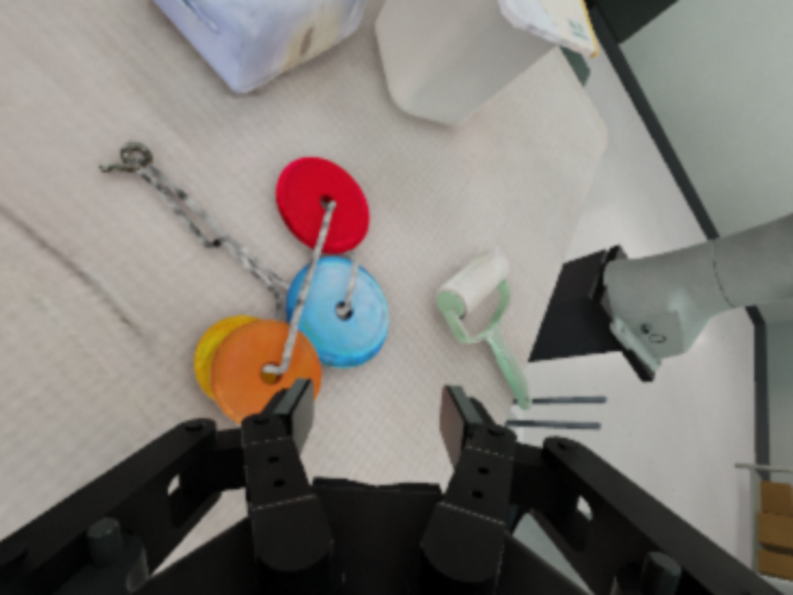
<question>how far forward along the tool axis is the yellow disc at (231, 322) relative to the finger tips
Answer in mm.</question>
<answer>Around 129 millimeters.</answer>
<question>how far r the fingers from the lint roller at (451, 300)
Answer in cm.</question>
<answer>Around 26.4 centimeters.</answer>
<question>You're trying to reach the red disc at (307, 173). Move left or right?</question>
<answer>Left.</answer>
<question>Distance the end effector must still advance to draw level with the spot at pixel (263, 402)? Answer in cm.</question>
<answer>Around 10.6 centimeters.</answer>
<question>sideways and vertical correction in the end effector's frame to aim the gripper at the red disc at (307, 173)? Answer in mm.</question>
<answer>Left 70 millimeters / up 134 millimeters.</answer>
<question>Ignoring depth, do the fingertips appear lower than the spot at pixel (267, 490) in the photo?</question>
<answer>No.</answer>
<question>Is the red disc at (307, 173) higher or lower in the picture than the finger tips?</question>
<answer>Higher.</answer>
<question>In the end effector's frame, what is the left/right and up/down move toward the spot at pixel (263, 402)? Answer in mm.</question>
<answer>Left 87 millimeters / down 48 millimeters.</answer>
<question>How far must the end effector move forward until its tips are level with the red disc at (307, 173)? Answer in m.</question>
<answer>Around 0.225 meters.</answer>
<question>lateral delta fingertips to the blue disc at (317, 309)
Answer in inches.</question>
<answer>Left 2.2 inches.</answer>
